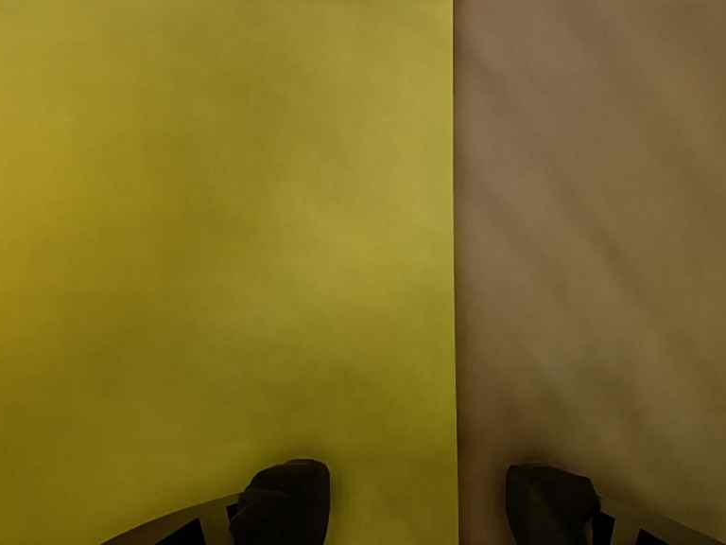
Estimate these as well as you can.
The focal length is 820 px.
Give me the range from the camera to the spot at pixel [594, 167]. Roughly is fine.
About 0.11 meters from the camera.
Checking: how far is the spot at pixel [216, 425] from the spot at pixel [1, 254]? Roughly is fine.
Roughly 0.04 meters.
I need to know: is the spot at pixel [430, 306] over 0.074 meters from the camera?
Yes
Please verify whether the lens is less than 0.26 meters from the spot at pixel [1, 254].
Yes
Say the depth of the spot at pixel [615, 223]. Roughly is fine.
0.12 meters from the camera.
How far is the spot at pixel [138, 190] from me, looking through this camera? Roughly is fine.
The camera is 0.12 meters from the spot at pixel [138, 190].
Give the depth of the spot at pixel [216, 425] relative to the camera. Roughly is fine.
It's roughly 0.12 meters from the lens.
